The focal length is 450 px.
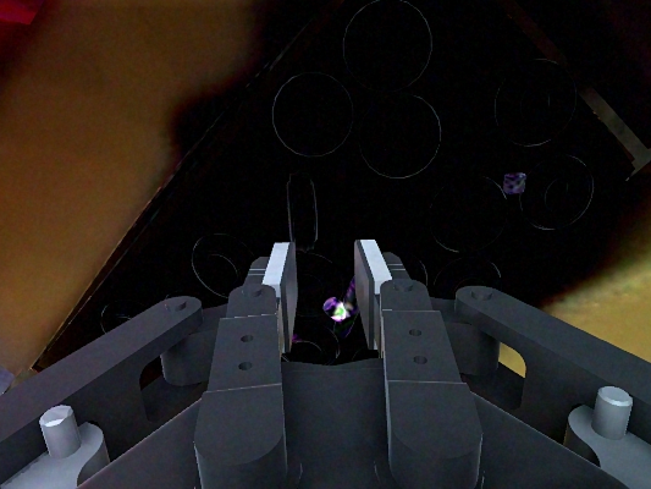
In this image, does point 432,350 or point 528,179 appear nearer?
point 432,350

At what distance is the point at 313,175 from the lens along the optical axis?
11.76 inches

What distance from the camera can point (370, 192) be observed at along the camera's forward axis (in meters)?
0.304

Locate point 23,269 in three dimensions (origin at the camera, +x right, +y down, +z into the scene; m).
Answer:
(-0.234, 0.019, 0.346)

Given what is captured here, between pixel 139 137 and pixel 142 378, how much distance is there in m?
0.261

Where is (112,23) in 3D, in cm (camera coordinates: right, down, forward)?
(-13.9, -14.4, 29.2)

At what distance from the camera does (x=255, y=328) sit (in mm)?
90

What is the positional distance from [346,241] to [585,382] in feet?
0.774

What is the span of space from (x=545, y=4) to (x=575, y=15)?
28 mm

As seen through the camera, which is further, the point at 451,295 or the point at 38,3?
the point at 38,3

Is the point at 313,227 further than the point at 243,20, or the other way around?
the point at 243,20

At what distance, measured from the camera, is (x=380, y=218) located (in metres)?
0.311

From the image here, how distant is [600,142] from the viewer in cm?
31.4

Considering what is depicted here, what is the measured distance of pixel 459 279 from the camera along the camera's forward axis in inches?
12.51

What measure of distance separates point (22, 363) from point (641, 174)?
1.688 feet

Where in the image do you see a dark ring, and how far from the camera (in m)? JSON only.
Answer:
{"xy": [373, 121], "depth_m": 0.275}

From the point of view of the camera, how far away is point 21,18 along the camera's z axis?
0.511m

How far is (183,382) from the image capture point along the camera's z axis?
11.2 centimetres
